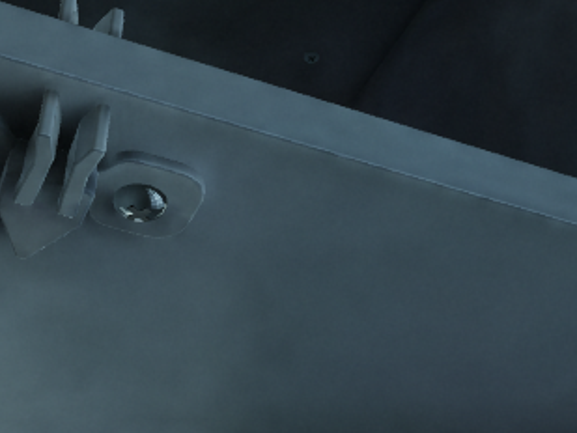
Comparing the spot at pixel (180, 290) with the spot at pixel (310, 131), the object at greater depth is the spot at pixel (180, 290).
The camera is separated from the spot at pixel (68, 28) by 0.14 m.
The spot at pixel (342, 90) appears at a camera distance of 0.55 m.
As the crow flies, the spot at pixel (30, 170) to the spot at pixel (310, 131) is 0.04 m.
